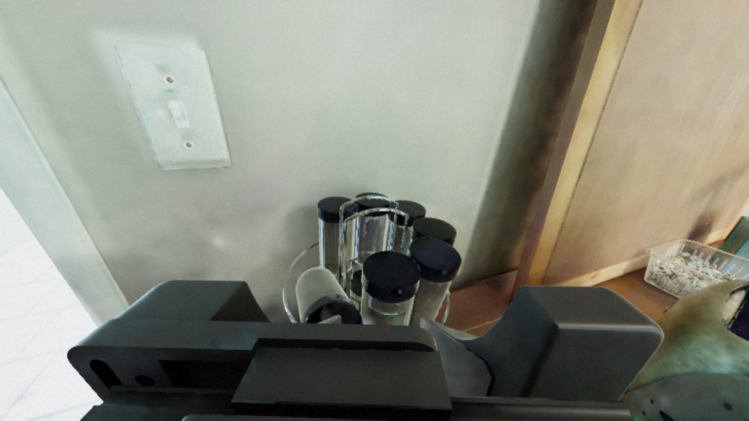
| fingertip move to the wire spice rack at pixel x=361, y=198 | Left: 0.020m, then up: 0.046m, then forward: 0.102m |
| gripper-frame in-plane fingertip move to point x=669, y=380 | Right: 0.267m, then down: 0.103m |
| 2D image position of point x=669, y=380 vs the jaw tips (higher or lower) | Lower |
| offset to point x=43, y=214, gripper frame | Left: 0.334m, then up: 0.030m, then forward: 0.089m |
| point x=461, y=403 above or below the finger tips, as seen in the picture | Below |
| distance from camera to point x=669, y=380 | 0.214m |
